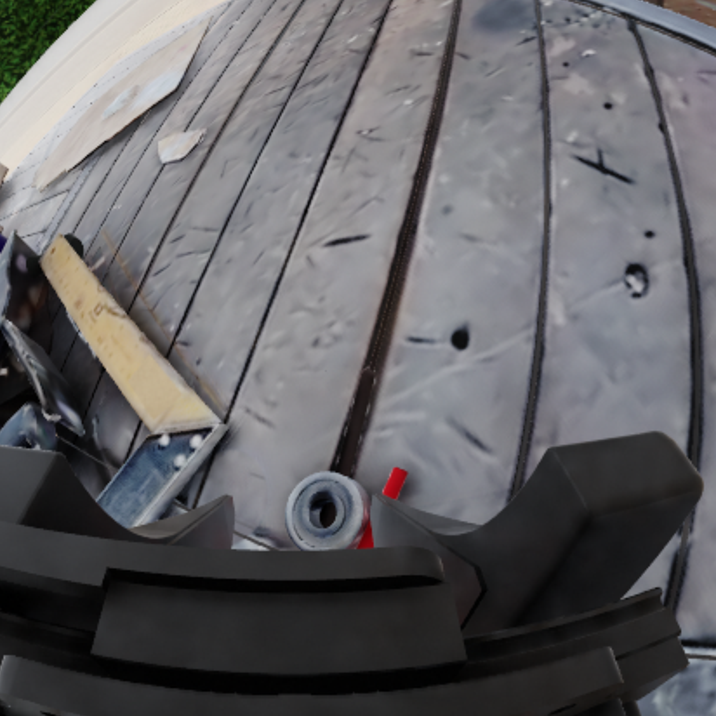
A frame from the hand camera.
the small grey ring at (304, 523) depth from viewpoint	8.2 inches
depth reading for the brown cardboard sheet at (143, 87)	23.9 inches
the yellow square ruler at (98, 320) distance from viewpoint	13.0 inches
measured depth of the spot at (6, 397)	12.2 inches
